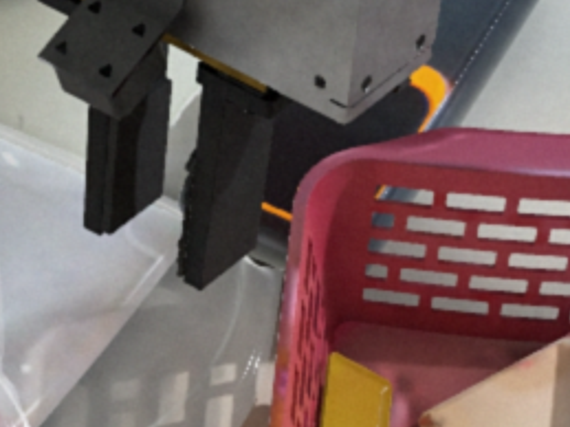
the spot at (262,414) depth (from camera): 1.3 m.
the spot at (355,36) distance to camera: 1.1 m.
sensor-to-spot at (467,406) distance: 1.3 m.
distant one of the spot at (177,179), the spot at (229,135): The spot at (177,179).
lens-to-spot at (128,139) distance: 1.2 m.
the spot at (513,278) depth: 1.3 m.
